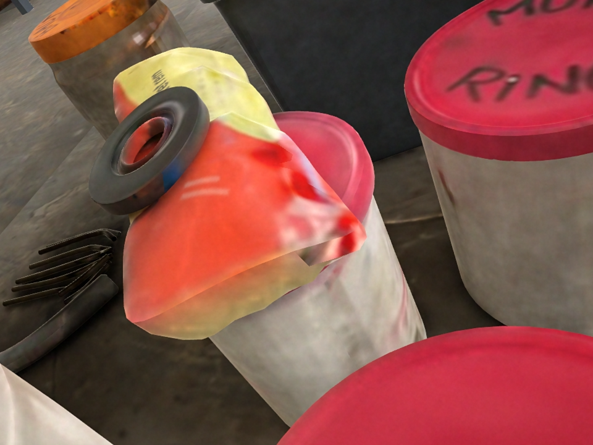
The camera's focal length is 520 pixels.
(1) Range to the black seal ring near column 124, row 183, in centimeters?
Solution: The estimated depth of the black seal ring near column 124, row 183 from the camera is 17.1 centimeters.
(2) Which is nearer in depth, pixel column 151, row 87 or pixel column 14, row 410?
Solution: Of the two, pixel column 151, row 87 and pixel column 14, row 410, the one nearest the camera is pixel column 14, row 410.
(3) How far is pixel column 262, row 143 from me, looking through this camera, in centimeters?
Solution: Pixel column 262, row 143 has a depth from the camera of 16.5 centimeters.
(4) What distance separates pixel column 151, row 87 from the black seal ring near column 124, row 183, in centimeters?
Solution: The distance separating pixel column 151, row 87 and the black seal ring near column 124, row 183 is roughly 8.1 centimeters.
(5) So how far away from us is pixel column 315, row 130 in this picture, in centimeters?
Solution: Pixel column 315, row 130 is at a depth of 21.0 centimeters.
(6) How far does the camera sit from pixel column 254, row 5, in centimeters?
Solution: From where the picture was taken, pixel column 254, row 5 is about 27.9 centimeters away.
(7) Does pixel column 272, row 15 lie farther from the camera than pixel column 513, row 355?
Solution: yes
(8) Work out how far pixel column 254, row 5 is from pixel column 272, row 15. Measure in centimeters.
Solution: The straight-line distance between pixel column 254, row 5 and pixel column 272, row 15 is 1.1 centimeters.
